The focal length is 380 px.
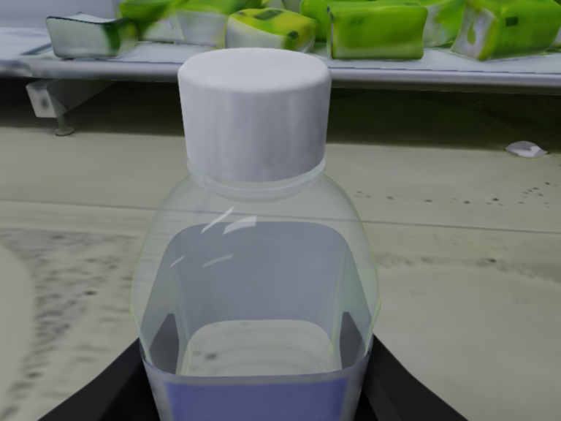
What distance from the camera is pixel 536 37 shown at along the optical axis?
18.97 inches

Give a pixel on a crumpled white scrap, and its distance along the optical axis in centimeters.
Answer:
(532, 151), 52.5 centimeters

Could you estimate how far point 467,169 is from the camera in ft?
1.634

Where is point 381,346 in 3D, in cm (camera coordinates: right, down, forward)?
(2.4, 3.2, 9.1)

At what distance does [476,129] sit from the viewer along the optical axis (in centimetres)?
61.7

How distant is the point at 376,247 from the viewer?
362 millimetres

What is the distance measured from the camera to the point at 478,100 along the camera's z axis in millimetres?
742

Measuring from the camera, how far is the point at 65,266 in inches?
13.34

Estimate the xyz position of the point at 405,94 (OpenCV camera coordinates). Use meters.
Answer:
(0.254, -0.235, 0.773)

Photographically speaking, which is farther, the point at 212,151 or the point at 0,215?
the point at 0,215

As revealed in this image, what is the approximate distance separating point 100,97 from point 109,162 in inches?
12.34

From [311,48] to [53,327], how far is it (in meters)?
0.455

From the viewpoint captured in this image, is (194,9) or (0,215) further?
(194,9)

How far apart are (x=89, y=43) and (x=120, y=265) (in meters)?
0.310

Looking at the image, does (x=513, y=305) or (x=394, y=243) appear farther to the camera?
(x=394, y=243)

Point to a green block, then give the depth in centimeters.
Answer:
(367, 31), 46.2 centimeters

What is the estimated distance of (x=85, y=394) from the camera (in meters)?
0.073

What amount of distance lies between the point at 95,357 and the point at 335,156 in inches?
14.98

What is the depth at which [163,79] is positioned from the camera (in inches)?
19.20
